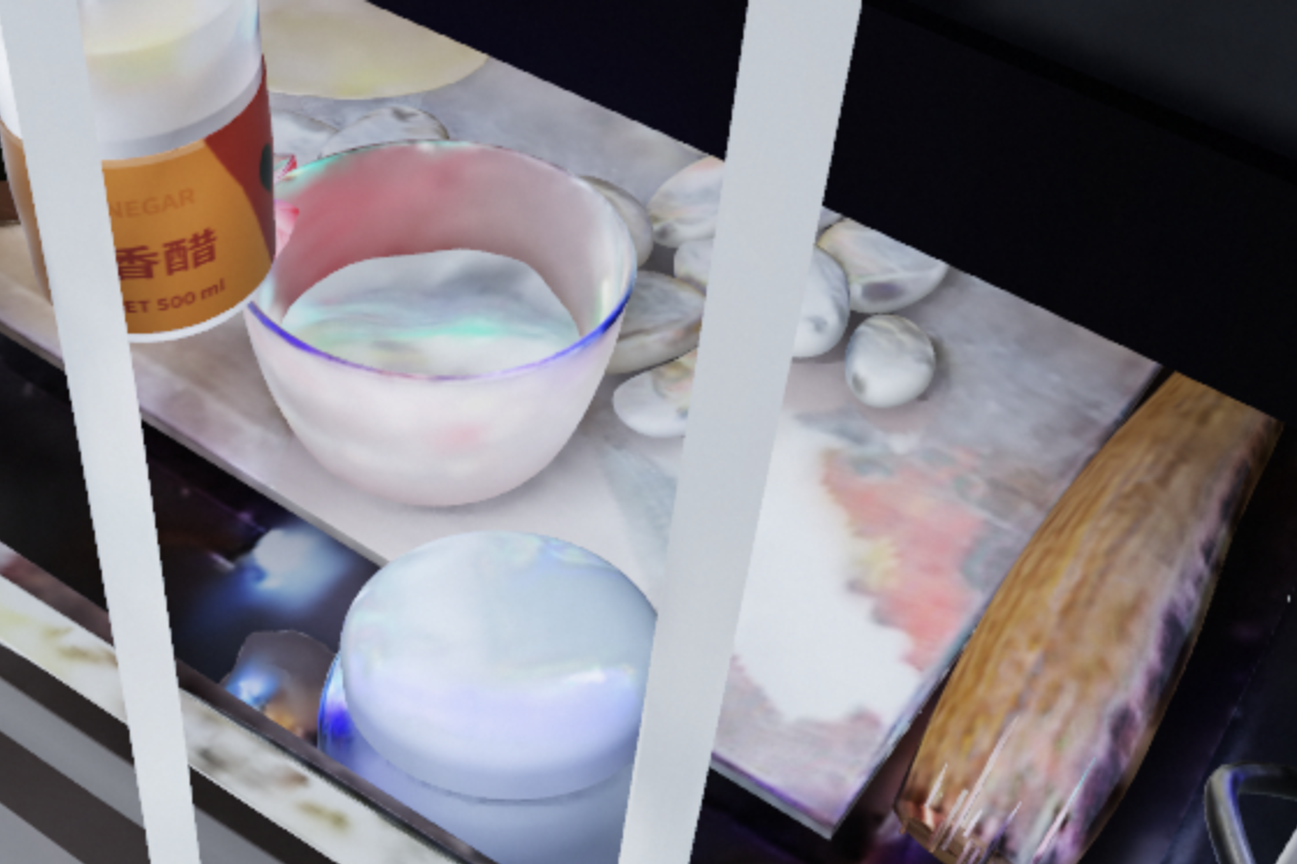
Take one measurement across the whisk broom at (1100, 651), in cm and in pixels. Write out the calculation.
Real span ≈ 7.8 cm
Endpoints: (993, 598), (1176, 689)
Span in pixels = √((1176 - 993)² + (689 - 598)²) = 204 px
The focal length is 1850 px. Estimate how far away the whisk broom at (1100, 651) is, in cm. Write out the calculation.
Distance from the camera = focal length × real span / span in pixels = 1850 × 7.8 / 204 = 70.7 cm
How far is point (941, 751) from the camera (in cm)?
69.2
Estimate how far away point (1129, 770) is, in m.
0.702
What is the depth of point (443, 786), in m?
0.586
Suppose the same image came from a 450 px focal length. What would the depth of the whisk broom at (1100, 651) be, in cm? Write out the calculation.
Distance from the camera = focal length × real span / span in pixels = 450 × 7.8 / 204 = 17.2 cm
